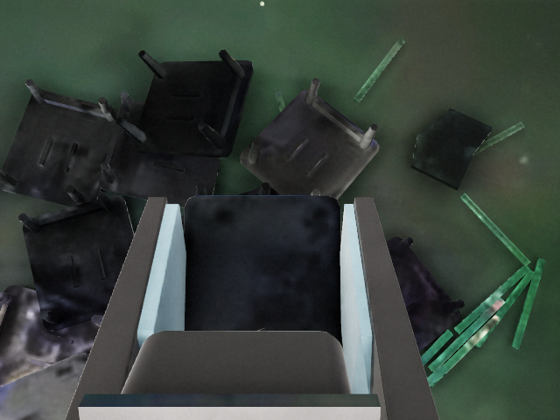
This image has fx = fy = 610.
1. Need to know: does aligning with the small black block require a leftward move of the jaws?
no
2. Need to know: does aligning with the green strip at (500, 236) require a leftward move of the jaws?
no
3. Need to know: does aligning with the green strips at (493, 304) require a leftward move of the jaws?
no
4. Need to know: does aligning with the dark square slab at (340, 150) require a leftward move of the jaws?
no
5. Along the line the hand is pointing, how far ahead of the fingertips does the green strip at (500, 236) lie? Give it in cm. No need to be exact. Digits only.
7
6. Along the approach direction, how far is the green strips at (493, 304) past the fingertips? Give it in cm. No need to be exact. Digits only.
4
7. How far does the arm still need to advance before the fingertips are even with the dark square slab at (340, 150)? Give it in cm. No need to be exact. Digits only.
9
8. the depth at the small black block? Give it in cm. No need to be exact. Digits only.
24
